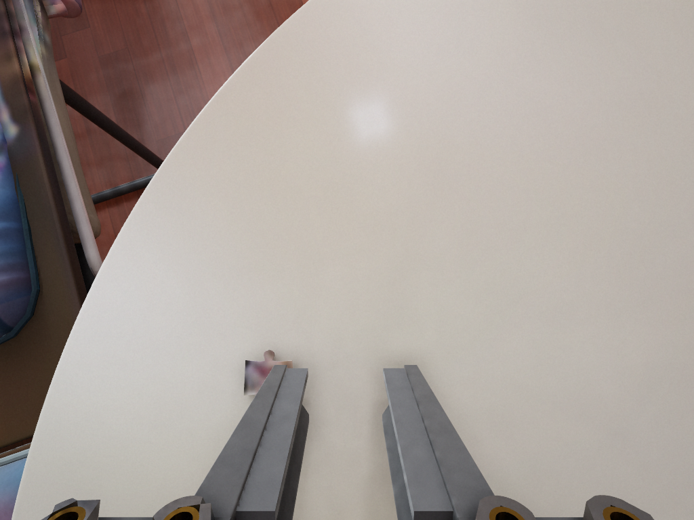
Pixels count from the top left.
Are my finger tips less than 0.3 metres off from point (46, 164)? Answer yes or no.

no

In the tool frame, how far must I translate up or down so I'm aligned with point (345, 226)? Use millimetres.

up by 57 millimetres

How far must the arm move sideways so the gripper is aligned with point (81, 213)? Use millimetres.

left by 319 millimetres

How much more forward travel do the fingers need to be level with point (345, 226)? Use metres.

0.046 metres

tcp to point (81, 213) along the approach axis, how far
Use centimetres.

29.8 centimetres

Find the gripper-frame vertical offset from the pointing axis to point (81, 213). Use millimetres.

up by 53 millimetres

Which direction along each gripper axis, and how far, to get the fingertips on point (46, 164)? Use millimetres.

left by 335 millimetres / up by 108 millimetres / forward by 278 millimetres

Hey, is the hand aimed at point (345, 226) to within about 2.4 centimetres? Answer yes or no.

no

